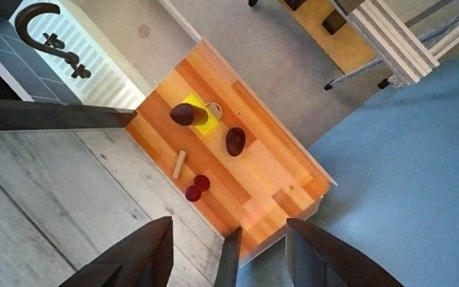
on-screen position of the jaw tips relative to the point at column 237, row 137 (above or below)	below
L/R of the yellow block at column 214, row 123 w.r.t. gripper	left
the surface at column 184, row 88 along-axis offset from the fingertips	27 centimeters
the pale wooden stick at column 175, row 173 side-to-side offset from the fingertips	left 11 centimeters
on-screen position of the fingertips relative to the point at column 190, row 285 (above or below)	above
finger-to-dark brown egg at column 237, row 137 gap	24 centimeters
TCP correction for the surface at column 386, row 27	right 23 centimeters; up 23 centimeters
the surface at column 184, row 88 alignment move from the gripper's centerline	left 9 centimeters; up 17 centimeters
